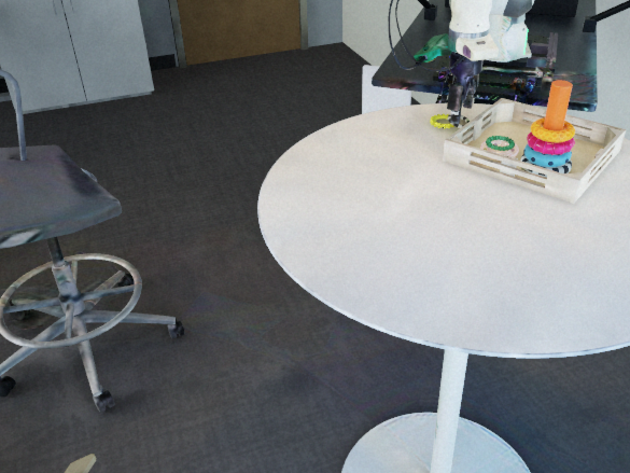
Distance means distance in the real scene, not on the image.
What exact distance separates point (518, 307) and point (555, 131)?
17.90 inches

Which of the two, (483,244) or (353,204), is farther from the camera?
(353,204)

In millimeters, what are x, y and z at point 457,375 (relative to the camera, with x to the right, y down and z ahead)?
(355, 347, 1594)

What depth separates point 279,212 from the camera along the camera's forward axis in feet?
4.216

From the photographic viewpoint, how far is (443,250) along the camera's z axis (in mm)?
1166

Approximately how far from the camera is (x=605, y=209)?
49.59 inches

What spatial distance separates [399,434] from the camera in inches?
82.30

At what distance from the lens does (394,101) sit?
265.8 centimetres

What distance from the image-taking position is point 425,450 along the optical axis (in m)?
2.036

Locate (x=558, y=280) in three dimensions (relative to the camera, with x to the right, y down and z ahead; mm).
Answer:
(415, 75, 1087)

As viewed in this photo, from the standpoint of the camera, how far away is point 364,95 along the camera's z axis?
268.6 cm

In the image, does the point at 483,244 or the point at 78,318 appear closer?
the point at 483,244

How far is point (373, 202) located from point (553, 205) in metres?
0.360

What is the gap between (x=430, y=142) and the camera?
4.961 ft

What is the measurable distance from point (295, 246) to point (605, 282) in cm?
54.4

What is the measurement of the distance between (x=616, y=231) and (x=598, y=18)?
4.091 feet

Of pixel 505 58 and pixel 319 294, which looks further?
pixel 505 58

